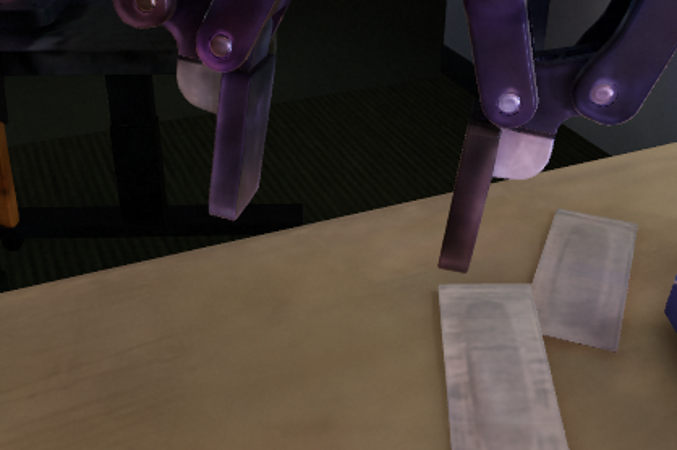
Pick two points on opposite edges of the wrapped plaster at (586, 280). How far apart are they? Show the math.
Actual span ≈ 3.5 cm
Edge pixels: (536, 270), (626, 288)
Apparent span = √((626 − 536)² + (288 − 270)²) = 92 px
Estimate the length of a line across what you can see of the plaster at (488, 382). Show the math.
Actual span ≈ 3.6 cm
Edge pixels: (447, 386), (552, 378)
Apparent span = √((552 − 447)² + (386 − 378)²) = 105 px
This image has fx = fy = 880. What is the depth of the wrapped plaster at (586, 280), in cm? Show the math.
Depth = focal length × actual span ÷ apparent span = 880 × 3.5 ÷ 92 = 33.5 cm
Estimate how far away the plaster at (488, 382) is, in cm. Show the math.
Depth = focal length × actual span ÷ apparent span = 880 × 3.6 ÷ 105 = 30.2 cm
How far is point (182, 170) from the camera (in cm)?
202.8
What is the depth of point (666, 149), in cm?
45.8
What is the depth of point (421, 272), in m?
0.36
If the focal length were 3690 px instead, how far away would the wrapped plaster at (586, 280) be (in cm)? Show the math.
Depth = focal length × actual span ÷ apparent span = 3690 × 3.5 ÷ 92 = 140.4 cm
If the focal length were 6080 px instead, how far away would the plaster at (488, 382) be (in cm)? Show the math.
Depth = focal length × actual span ÷ apparent span = 6080 × 3.6 ÷ 105 = 208.5 cm
